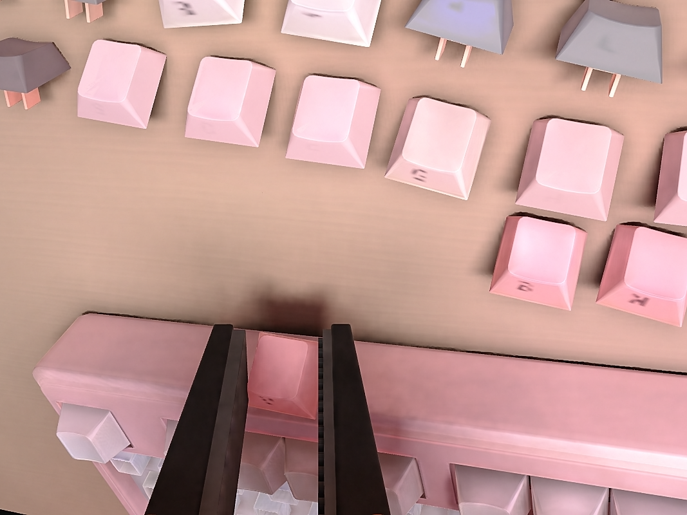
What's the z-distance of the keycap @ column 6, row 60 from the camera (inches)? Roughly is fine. 7 in
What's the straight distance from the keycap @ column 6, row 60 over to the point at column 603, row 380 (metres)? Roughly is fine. 0.16 m
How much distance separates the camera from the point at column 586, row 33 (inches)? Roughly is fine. 6 in
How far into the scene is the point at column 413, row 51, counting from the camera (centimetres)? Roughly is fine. 17 cm
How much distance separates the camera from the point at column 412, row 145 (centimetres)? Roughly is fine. 17 cm
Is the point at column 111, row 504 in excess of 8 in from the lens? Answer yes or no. yes
